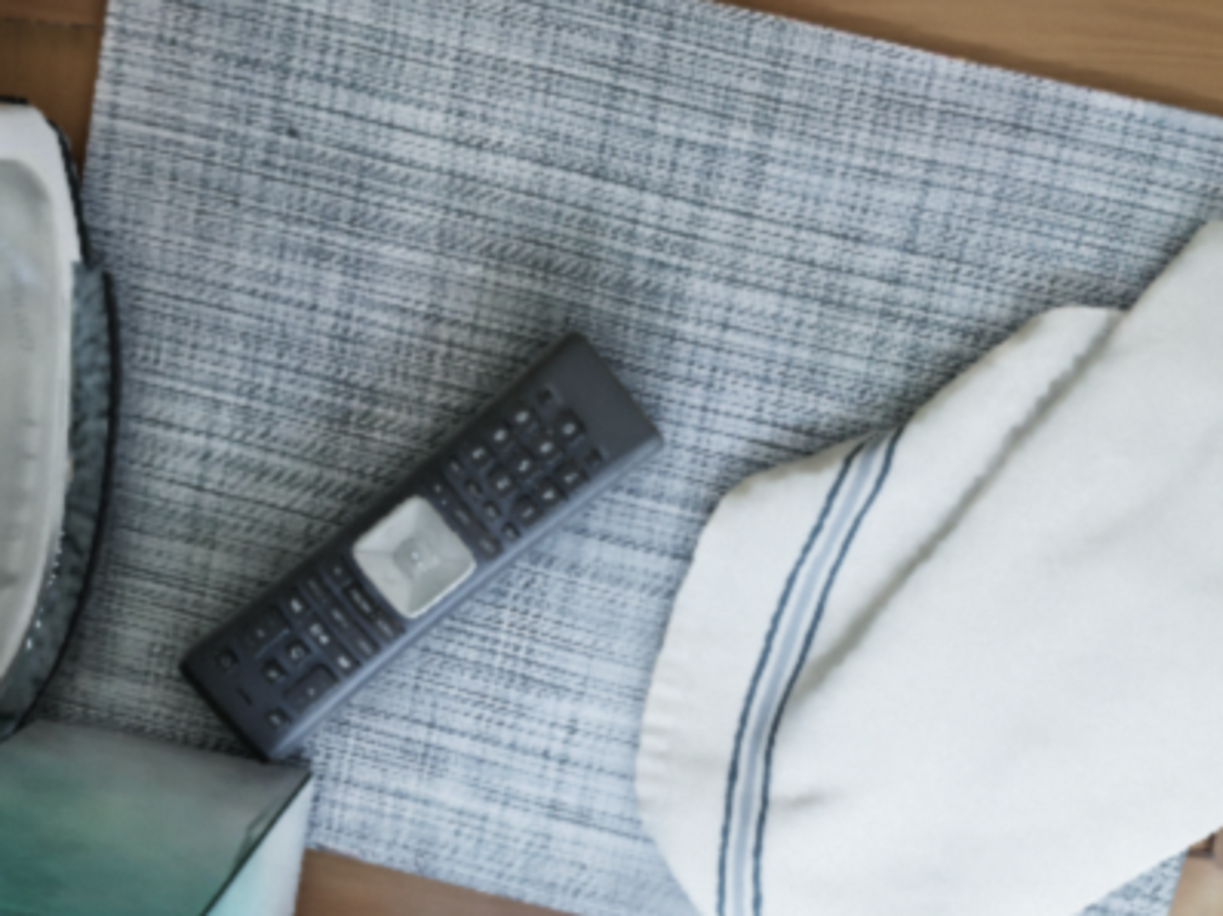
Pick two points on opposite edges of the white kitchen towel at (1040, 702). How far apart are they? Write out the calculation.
Actual span ≈ 18.7 cm
Opposite edges: (889, 430), (1136, 875)
Apparent span = √((1136 − 889)² + (875 − 430)²) = 509 px
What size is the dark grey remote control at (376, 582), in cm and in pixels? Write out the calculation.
Actual span ≈ 18.6 cm
Opposite edges: (215, 713), (622, 384)
Apparent span = √((622 − 215)² + (713 − 384)²) = 523 px
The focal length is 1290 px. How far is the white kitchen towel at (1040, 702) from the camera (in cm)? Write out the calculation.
Depth = focal length × actual span ÷ apparent span = 1290 × 18.7 ÷ 509 = 47.4 cm
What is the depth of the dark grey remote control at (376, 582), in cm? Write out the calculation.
Depth = focal length × actual span ÷ apparent span = 1290 × 18.6 ÷ 523 = 45.9 cm
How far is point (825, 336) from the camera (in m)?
0.453
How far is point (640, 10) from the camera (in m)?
0.437
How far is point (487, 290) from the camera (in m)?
0.456
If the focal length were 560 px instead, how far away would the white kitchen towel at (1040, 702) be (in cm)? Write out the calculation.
Depth = focal length × actual span ÷ apparent span = 560 × 18.7 ÷ 509 = 20.6 cm
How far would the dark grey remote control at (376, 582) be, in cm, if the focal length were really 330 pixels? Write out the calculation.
Depth = focal length × actual span ÷ apparent span = 330 × 18.6 ÷ 523 = 11.7 cm
